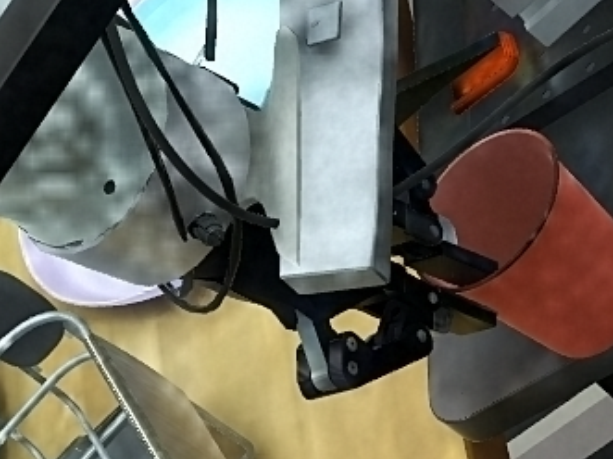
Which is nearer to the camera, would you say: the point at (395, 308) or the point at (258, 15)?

The point at (395, 308)

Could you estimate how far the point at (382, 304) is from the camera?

1.51 m

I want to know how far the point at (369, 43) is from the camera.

1.37 m

